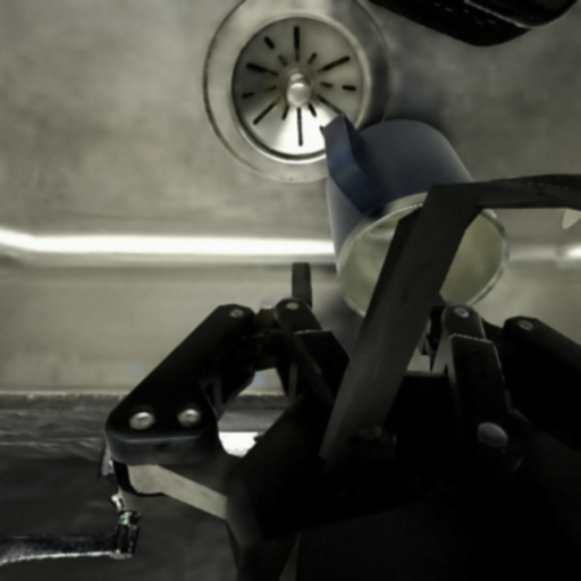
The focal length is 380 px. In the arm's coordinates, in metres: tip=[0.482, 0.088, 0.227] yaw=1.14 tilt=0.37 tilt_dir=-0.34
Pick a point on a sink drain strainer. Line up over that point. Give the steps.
Sink drain strainer: pixel (312, 57)
Spot straight below the gripper: (329, 137)
Offset right in the image ≈ -0.016 m
Offset up in the image ≈ 0.046 m
Image right, in the arm's axes = (cos(yaw), sin(yaw)) = (cos(1.14), sin(1.14)) = (0.418, 0.909)
Image up, in the arm's axes = (-sin(yaw), cos(yaw)) = (-0.909, 0.418)
Move = offset right * image right + offset up * image up = -0.016 * (0.418, 0.909) + 0.046 * (-0.909, 0.418) = (-0.049, 0.005) m
Target = tip + move = (0.482, 0.088) + (-0.049, 0.005) = (0.433, 0.093) m
Distance to move = sqrt((-0.049)^2 + 0.005^2) = 0.049 m
Already lined up (within 0.02 m)? 0.049 >= 0.02, so no
